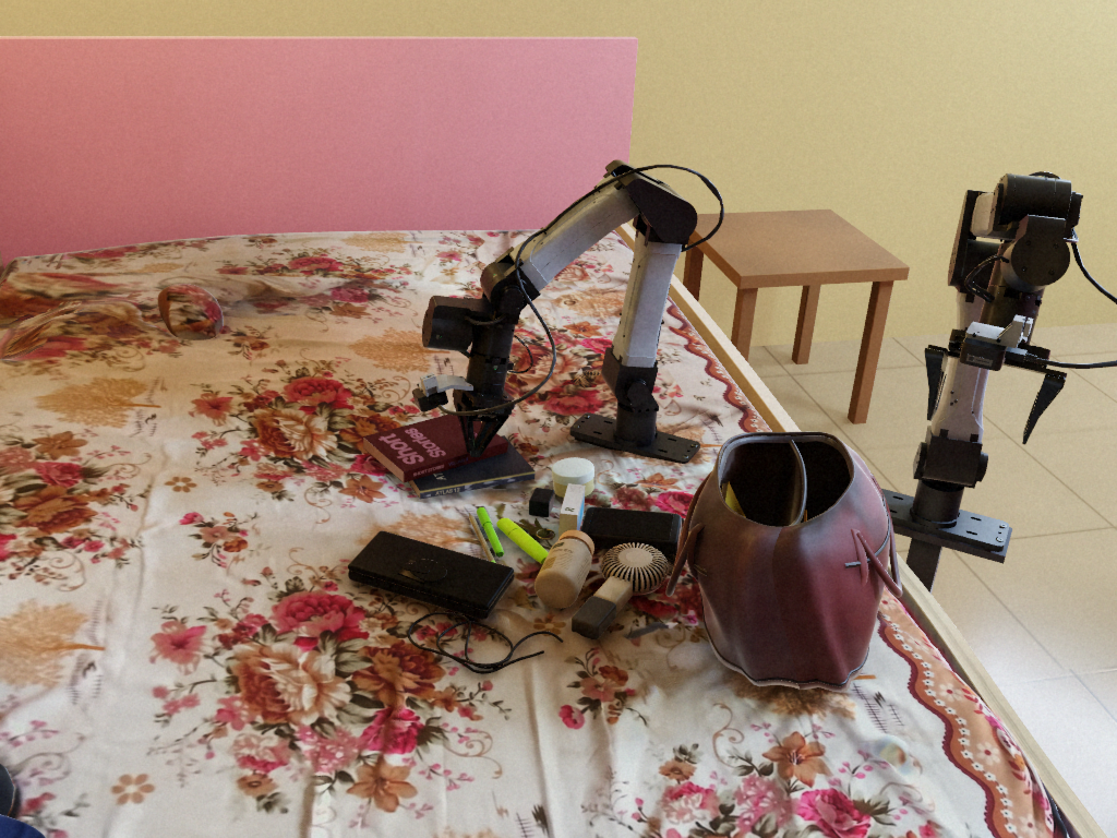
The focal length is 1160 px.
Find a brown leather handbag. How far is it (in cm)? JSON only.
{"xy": [771, 573], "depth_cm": 120.5}
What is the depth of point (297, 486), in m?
1.646
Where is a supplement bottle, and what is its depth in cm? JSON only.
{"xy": [564, 590], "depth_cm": 141.6}
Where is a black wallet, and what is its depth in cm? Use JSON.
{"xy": [442, 569], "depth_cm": 144.2}
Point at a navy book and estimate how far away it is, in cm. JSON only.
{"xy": [502, 465], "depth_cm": 172.4}
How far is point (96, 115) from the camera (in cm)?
235.1
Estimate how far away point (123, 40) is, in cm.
229.7
